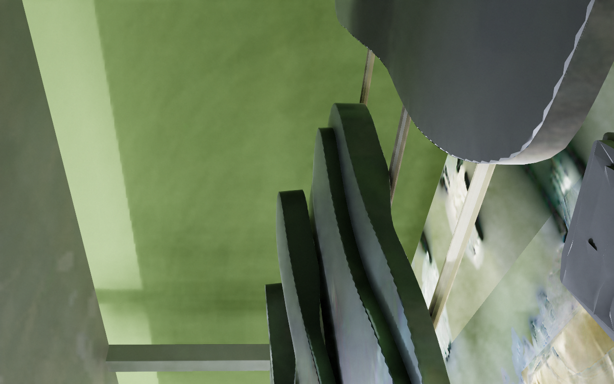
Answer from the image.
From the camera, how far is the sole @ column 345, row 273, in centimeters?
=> The camera sees the sole @ column 345, row 273 at a depth of 24.4 cm.
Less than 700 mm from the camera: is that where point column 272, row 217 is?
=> no
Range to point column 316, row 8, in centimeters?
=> In camera coordinates, point column 316, row 8 has a depth of 85.5 cm.
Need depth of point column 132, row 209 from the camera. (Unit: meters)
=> Point column 132, row 209 has a depth from the camera of 1.087 m.
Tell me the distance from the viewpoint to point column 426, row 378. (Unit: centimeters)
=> Point column 426, row 378 has a depth from the camera of 16.2 cm.
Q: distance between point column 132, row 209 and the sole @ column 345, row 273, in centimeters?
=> The 3D distance between point column 132, row 209 and the sole @ column 345, row 273 comes to 92.0 cm.
